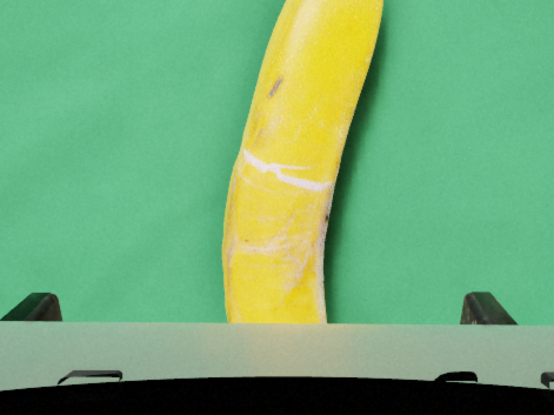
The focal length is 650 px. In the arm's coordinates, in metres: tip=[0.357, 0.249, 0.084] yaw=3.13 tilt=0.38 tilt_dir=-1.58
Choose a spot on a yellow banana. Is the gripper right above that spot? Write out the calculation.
Yellow banana: at (293, 124)
Going straight down, the gripper lands at: (273, 272)
Offset right in the picture ≈ 0.006 m
Offset up in the picture ≈ 0.044 m
Picture right, in the arm's axes = (cos(yaw), sin(yaw)) = (cos(3.13), sin(3.13)) = (-1.000, 0.012)
Picture up, in the arm's axes = (-sin(yaw), cos(yaw)) = (-0.012, -1.000)
Move = offset right × picture right + offset up × picture up = 0.006 × (-1.000, 0.012) + 0.044 × (-0.012, -1.000) = (-0.007, -0.044) m
Target = tip + move = (0.357, 0.249) + (-0.007, -0.044) = (0.350, 0.205) m
Length of the move = √((-0.007)² + (-0.044)²) = 0.045 m
Lined up (within 0.02 m)? 0.045 ≥ 0.02, so no
